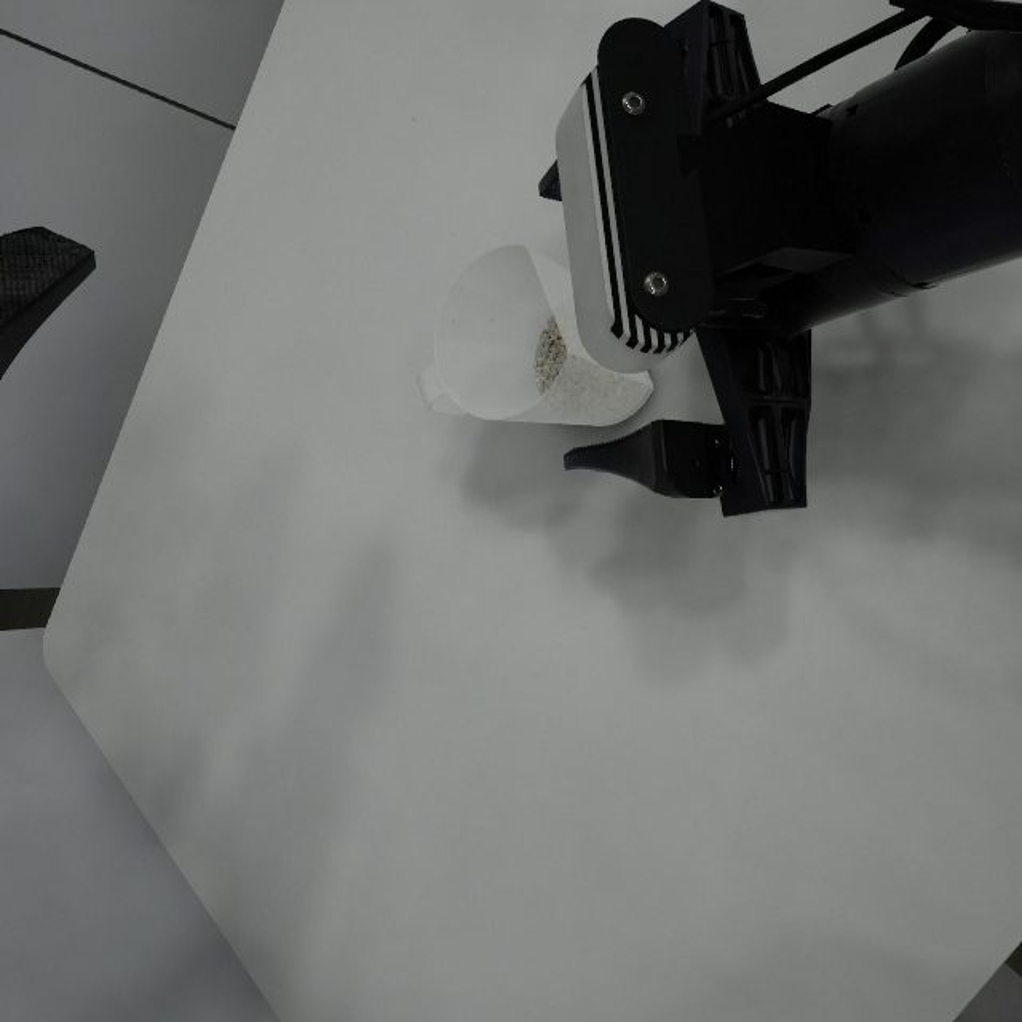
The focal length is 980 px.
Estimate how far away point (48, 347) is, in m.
0.703
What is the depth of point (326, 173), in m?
0.578
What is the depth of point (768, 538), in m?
0.406
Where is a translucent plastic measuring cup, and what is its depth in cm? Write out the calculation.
Position in the image: (483, 339)
Edge pixels: (532, 421), (542, 254)
Apparent size = sqrt((542 - 532)^2 + (421 - 254)^2) = 167 px
Physical size ≈ 6.7 cm
Depth = focal length * physical size / apparent size = 980 * 6.7 / 167 = 39.3 cm
